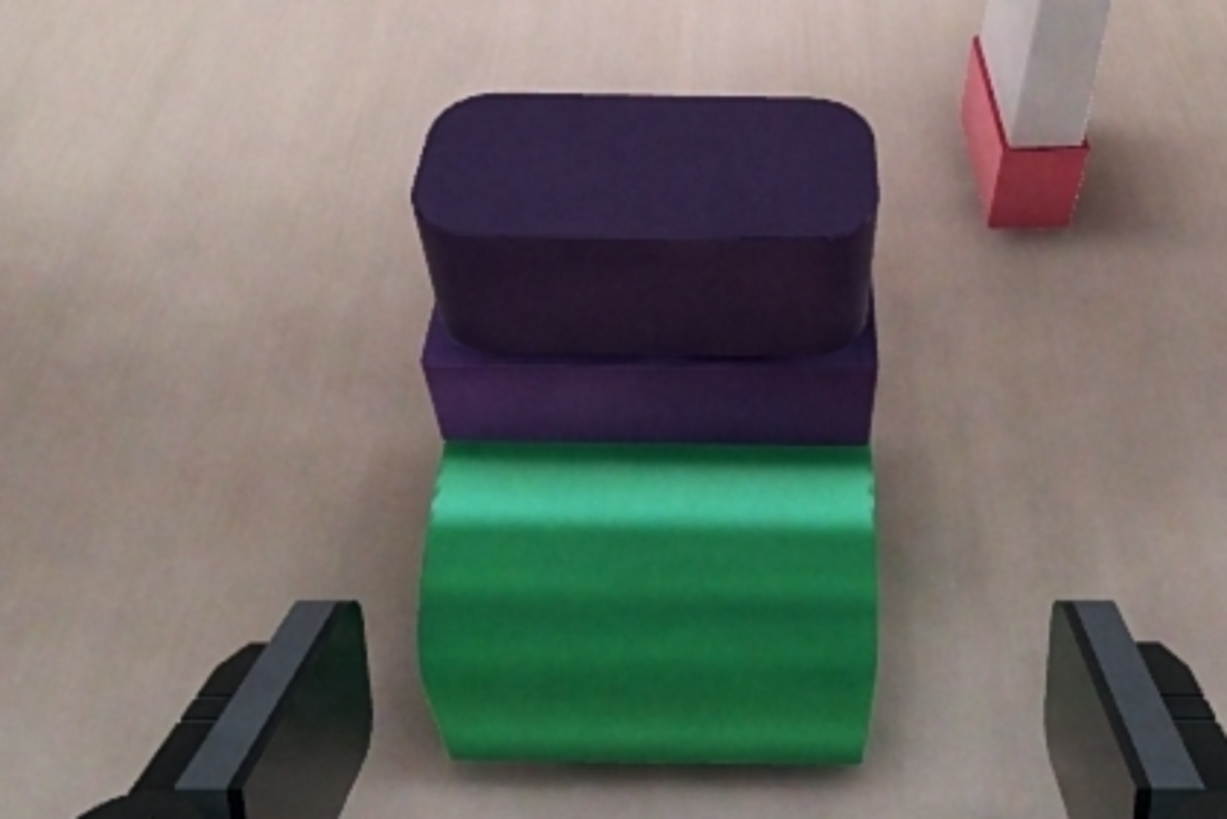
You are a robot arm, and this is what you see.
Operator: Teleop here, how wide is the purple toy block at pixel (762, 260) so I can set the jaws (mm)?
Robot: 57
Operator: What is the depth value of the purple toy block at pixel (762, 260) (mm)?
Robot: 162
